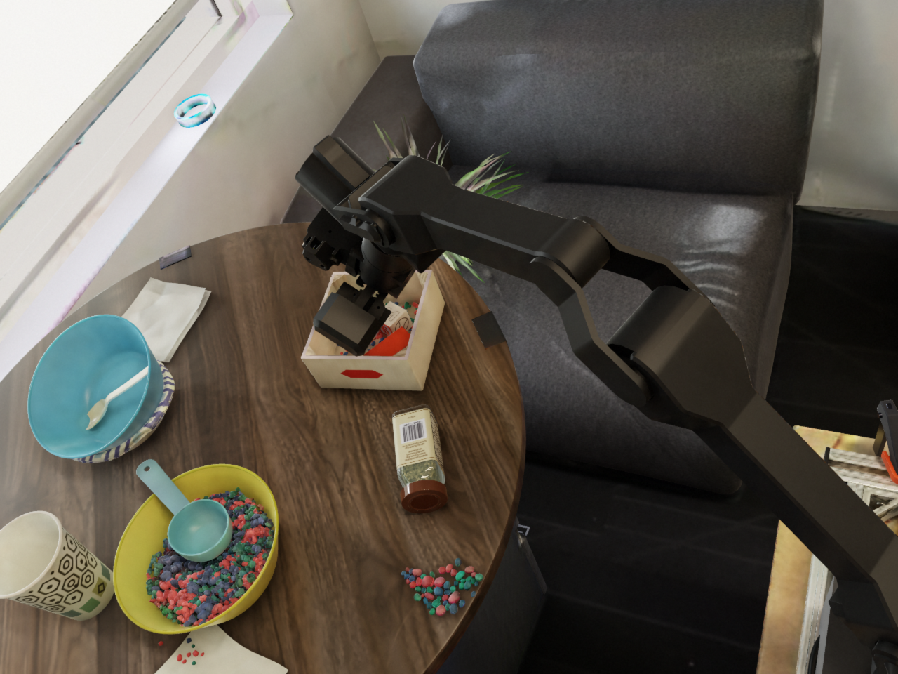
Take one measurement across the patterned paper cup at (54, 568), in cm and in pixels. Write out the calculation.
Actual size ~ 8.1 cm
Endpoints: (43, 609), (66, 530)
Size in pixels = sqrt((66 - 43)**2 + (609 - 530)**2) = 82 px
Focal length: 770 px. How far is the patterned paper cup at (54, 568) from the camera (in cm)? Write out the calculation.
Distance from the camera = focal length * actual size / size in pixels = 770 * 8.1 / 82 = 76.1 cm
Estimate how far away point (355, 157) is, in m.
0.707
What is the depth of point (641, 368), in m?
0.491
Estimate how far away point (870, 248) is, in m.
2.126
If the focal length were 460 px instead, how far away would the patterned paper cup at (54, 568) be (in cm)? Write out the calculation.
Distance from the camera = focal length * actual size / size in pixels = 460 * 8.1 / 82 = 45.4 cm
